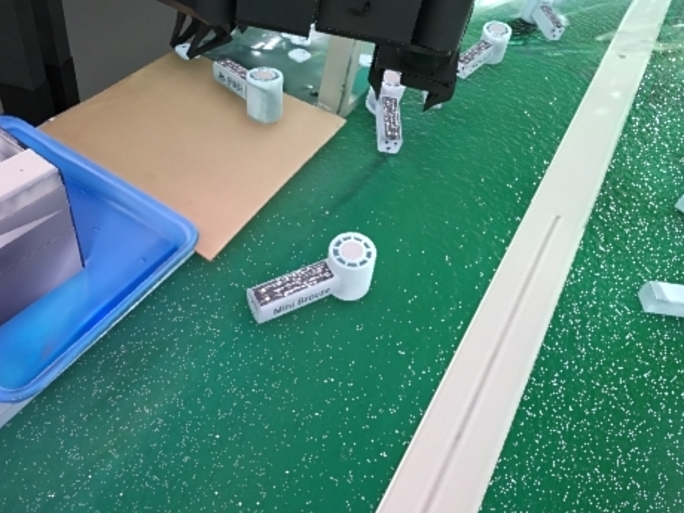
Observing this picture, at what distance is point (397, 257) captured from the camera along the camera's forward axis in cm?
70.9

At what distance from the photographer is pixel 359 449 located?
21.29 inches

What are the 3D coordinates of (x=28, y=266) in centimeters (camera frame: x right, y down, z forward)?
(-29.4, 1.0, 50.4)

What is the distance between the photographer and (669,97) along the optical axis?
1.140m

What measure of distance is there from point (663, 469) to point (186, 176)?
2.033ft

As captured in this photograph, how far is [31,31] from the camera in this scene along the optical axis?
948mm

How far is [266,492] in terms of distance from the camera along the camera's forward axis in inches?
19.65

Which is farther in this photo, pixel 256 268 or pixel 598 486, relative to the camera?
pixel 256 268

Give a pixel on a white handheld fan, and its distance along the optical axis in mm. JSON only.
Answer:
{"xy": [491, 31], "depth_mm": 1053}

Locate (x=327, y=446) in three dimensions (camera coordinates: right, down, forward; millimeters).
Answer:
(-15, 178, 536)

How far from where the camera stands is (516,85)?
3.476 ft

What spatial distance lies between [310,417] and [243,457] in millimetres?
74

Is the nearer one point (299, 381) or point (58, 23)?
point (299, 381)

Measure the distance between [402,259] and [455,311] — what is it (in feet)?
0.302

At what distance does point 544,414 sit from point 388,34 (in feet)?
1.400

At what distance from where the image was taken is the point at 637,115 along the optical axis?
42.05 inches

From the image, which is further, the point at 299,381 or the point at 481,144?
the point at 481,144

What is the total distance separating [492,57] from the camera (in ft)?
3.542
